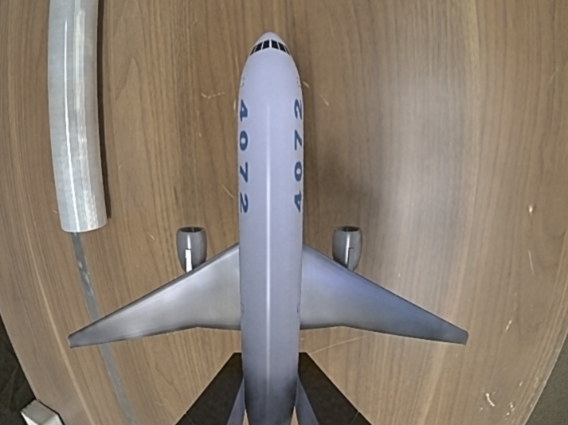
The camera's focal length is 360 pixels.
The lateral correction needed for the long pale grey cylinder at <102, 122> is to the left.
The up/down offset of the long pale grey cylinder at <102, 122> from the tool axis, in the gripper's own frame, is 3.7 centimetres up.
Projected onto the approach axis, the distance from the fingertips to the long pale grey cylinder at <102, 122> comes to 21.3 centimetres.
